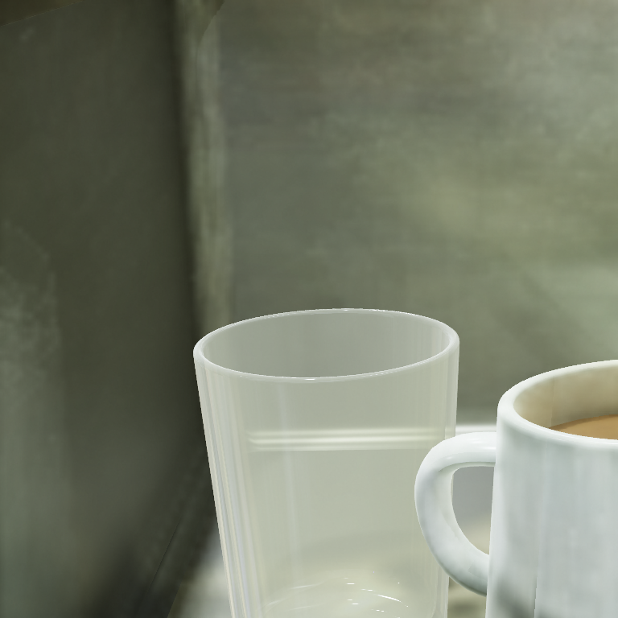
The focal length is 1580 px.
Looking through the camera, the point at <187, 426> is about 641 mm away.
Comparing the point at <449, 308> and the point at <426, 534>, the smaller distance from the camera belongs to the point at <426, 534>.
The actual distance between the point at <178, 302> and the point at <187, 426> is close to 52 mm.
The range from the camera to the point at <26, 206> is 419 mm.
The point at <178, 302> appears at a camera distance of 628 mm.
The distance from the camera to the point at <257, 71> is 641 mm.
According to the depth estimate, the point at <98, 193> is 500 mm from the camera.
